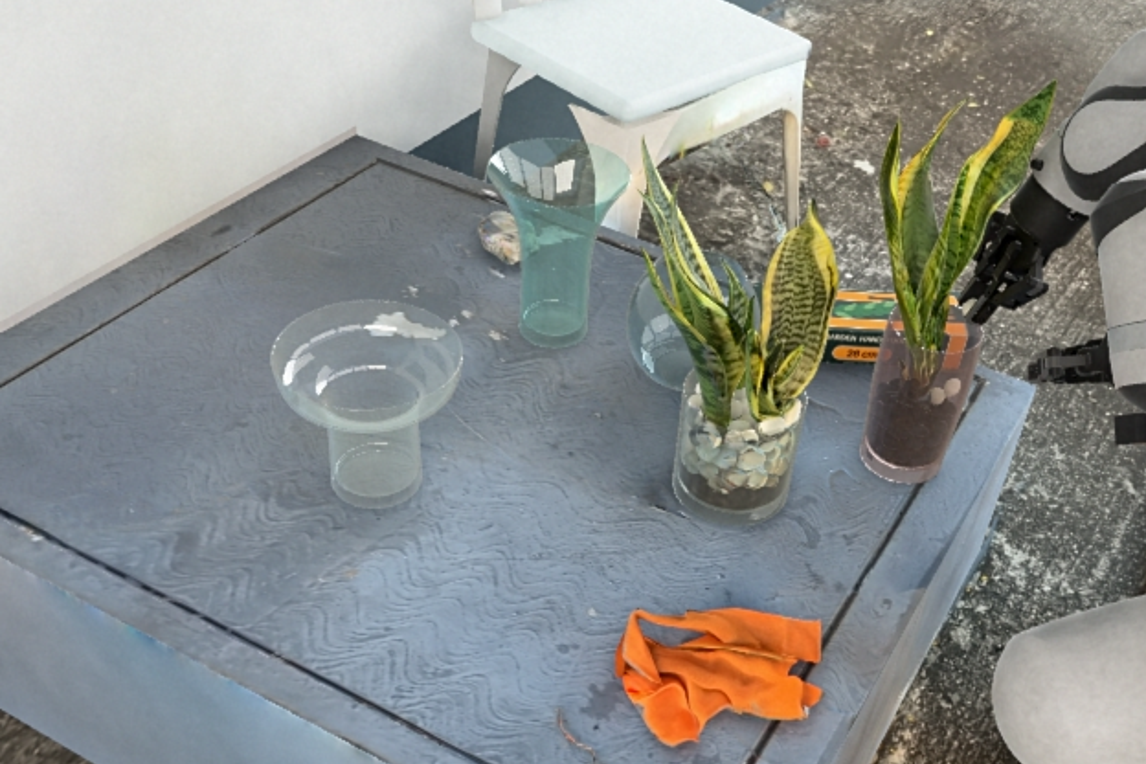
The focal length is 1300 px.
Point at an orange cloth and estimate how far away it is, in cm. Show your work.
Position in the image: (753, 652)
Endpoints: (623, 677), (798, 677)
Apparent span = 798 − 623 = 175 px
Actual span ≈ 16.7 cm
Distance = focal length × actual span / apparent span = 1300 × 16.7 / 175 = 124.1 cm
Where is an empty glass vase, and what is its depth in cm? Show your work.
Position in the image: (375, 399)
Endpoints: (335, 303), (420, 456)
Apparent span = √((420 − 335)² + (456 − 303)²) = 175 px
Actual span ≈ 18.3 cm
Distance = focal length × actual span / apparent span = 1300 × 18.3 / 175 = 135.9 cm
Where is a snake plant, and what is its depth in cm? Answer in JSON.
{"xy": [924, 276], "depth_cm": 136.9}
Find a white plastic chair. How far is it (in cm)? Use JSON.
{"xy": [757, 67], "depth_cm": 205.4}
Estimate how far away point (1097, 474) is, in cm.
204.5
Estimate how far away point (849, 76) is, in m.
3.054
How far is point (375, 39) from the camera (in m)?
1.960
